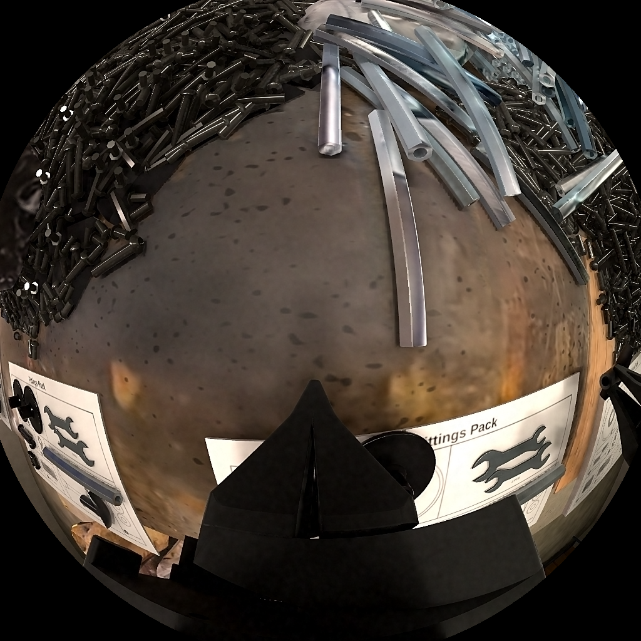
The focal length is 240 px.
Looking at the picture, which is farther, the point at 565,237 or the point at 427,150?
the point at 565,237

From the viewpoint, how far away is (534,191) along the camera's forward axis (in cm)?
13.9

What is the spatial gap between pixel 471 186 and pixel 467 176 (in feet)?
0.069

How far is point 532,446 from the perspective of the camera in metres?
0.137

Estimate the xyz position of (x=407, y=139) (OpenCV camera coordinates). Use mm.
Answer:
(53, -110, 107)

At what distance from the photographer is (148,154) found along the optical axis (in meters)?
0.133

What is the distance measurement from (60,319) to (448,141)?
41.4 cm

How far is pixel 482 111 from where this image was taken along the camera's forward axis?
0.098 meters

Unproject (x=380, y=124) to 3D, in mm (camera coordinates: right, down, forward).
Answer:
(46, -150, 132)

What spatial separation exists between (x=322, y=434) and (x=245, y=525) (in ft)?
0.117

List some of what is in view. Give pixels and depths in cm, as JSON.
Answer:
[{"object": "tube", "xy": [388, 149], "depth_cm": 13.1}]

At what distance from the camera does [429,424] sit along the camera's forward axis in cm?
14.2

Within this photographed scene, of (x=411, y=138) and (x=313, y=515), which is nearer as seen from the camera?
(x=411, y=138)

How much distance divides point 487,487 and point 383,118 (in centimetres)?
32.8

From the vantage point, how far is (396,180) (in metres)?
0.130

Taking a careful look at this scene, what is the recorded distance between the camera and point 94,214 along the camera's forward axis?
14.0 cm

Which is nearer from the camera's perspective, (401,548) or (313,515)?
(401,548)

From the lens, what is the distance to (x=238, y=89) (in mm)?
119
